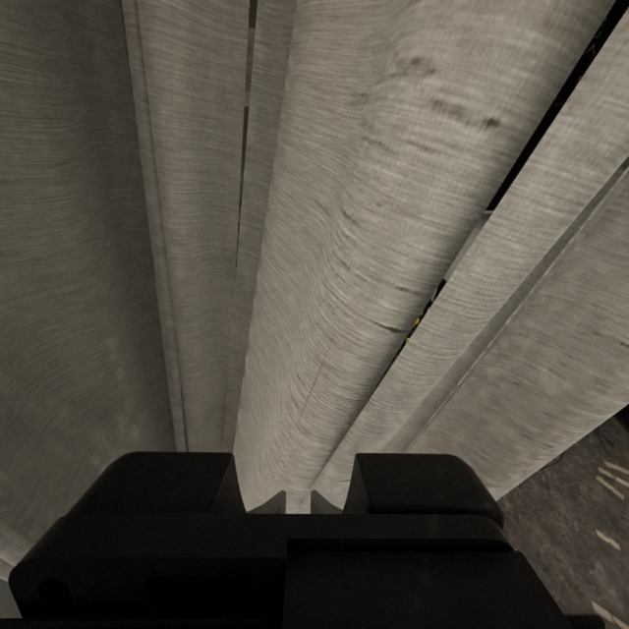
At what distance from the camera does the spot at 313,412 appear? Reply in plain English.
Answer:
The camera sees the spot at 313,412 at a depth of 160 mm.
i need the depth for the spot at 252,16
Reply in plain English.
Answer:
In camera coordinates, the spot at 252,16 has a depth of 1159 mm.
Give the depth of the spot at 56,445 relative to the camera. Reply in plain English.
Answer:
In camera coordinates, the spot at 56,445 has a depth of 312 mm.
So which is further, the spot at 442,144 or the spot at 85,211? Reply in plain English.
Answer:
In terms of distance to the camera, between the spot at 442,144 and the spot at 85,211 the larger belongs to the spot at 85,211.
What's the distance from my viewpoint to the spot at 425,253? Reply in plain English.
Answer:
The distance between the lens and the spot at 425,253 is 98 mm.
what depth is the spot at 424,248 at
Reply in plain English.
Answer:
In this image, the depth of the spot at 424,248 is roughly 97 mm.
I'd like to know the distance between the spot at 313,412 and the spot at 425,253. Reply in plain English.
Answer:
Taking depth into account, the spot at 313,412 and the spot at 425,253 are 110 mm apart.
